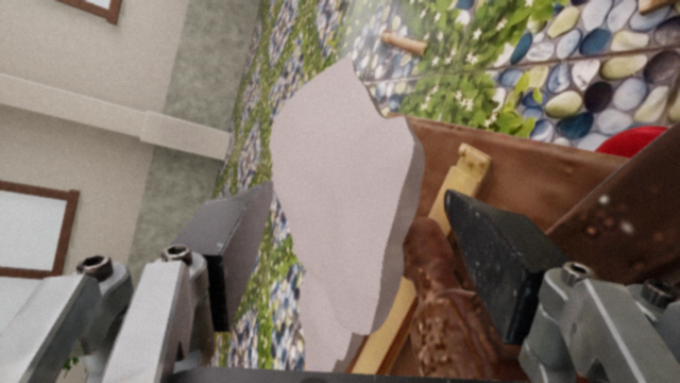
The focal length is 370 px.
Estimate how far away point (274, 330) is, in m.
1.375
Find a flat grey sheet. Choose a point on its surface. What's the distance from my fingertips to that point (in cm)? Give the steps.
Where the fingertips would meet: pixel (358, 190), depth ≈ 13.7 cm
Flat grey sheet: pixel (330, 154), depth ≈ 15.9 cm
Forward = object depth - fingertip depth = 15.9 - 13.7 = 2.2 cm
Right of the fingertips ≈ -1.1 cm
Down from the fingertips ≈ -1.5 cm
Total distance = √(forward² + right² + down²) = √(2.2² + (-1.1)² + (-1.5)²) = 2.9 cm
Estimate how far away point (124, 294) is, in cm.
6.6
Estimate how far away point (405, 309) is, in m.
0.204
